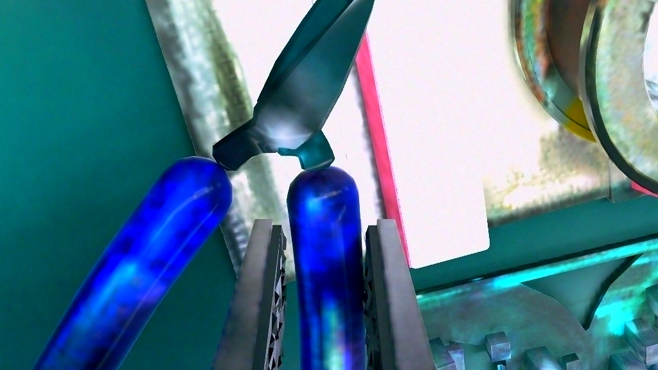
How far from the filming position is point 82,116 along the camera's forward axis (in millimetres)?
200

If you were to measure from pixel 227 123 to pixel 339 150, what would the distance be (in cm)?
3.6

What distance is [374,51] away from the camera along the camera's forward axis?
18.7 centimetres

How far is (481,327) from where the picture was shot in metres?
0.252

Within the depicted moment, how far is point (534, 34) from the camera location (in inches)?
7.92

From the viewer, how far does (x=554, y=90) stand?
0.210 m

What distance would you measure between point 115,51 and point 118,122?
21mm

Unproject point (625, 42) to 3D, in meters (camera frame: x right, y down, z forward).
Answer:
(0.073, -0.035, 0.168)

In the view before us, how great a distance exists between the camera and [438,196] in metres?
0.210

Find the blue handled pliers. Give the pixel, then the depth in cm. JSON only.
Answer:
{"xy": [97, 338], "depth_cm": 13.7}

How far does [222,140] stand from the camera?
13.3 cm

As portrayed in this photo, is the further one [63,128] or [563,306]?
[563,306]

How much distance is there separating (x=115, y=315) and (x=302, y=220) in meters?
0.042

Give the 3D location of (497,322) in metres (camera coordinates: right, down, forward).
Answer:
(0.062, 0.051, 0.252)

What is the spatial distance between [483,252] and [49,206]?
0.480ft

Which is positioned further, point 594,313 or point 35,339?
point 594,313

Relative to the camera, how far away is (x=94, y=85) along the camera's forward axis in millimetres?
196
